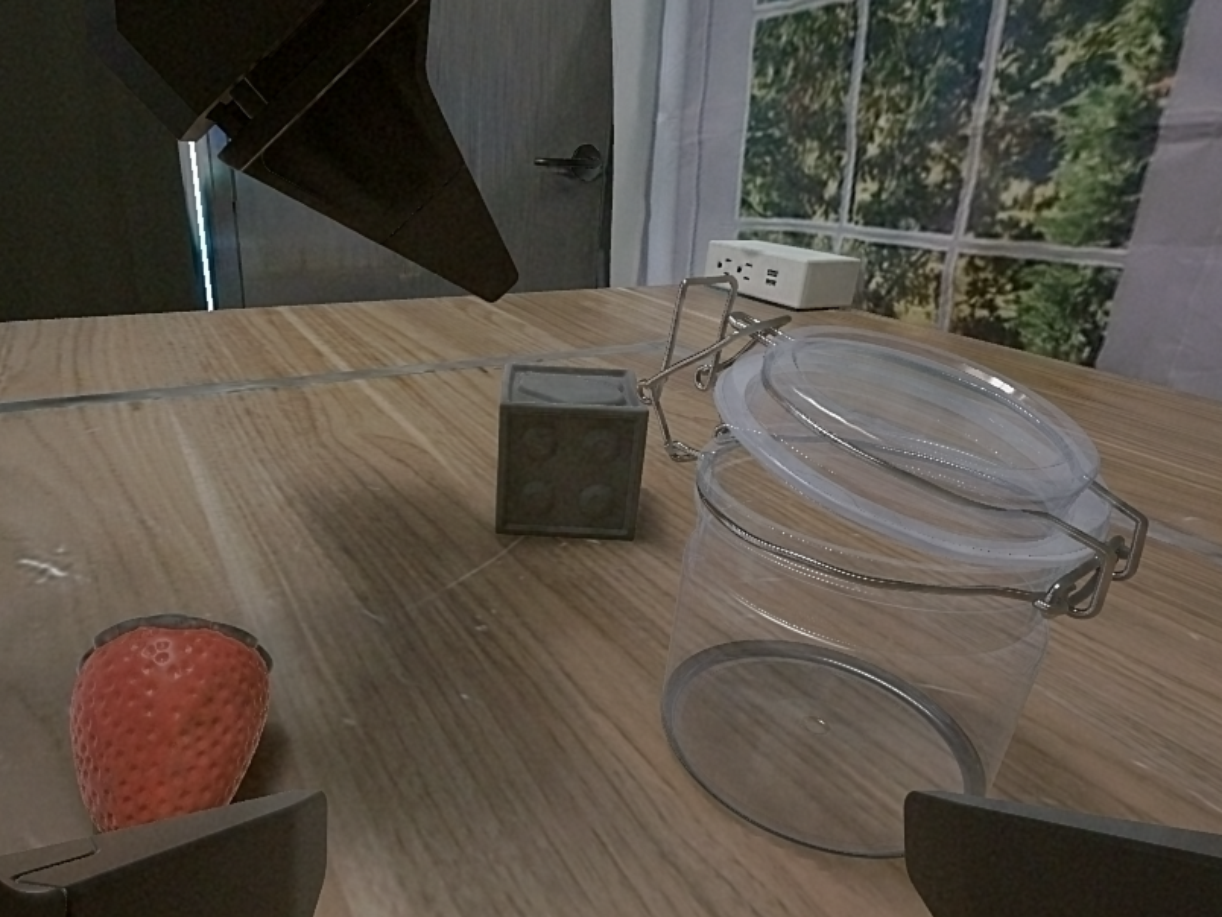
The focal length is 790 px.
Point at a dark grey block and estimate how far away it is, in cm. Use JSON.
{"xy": [549, 461], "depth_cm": 29.9}
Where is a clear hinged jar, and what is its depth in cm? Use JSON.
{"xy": [900, 596], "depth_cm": 14.7}
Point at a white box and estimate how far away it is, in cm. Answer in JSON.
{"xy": [757, 276], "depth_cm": 77.6}
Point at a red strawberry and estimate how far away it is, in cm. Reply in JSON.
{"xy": [142, 759], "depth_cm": 16.1}
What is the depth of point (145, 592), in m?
0.264
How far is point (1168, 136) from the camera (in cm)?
52.7
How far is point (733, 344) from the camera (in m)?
0.616
